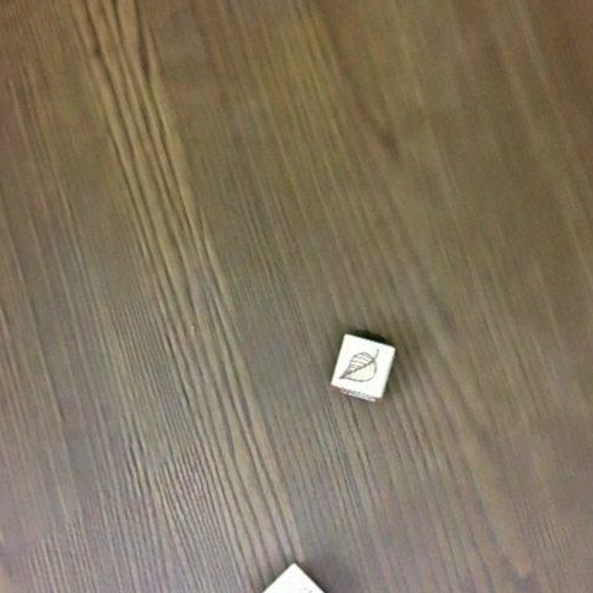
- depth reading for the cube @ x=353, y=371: 168 centimetres
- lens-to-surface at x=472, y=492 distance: 170 centimetres
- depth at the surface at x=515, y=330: 171 centimetres
